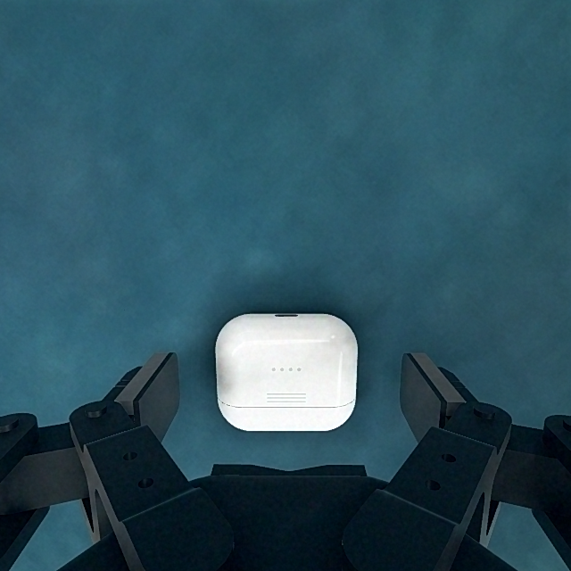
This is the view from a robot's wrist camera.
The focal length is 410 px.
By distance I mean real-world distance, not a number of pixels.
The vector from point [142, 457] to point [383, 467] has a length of 134 millimetres.
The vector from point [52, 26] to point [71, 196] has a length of 57 millimetres.
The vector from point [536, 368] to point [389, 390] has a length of 61 millimetres.
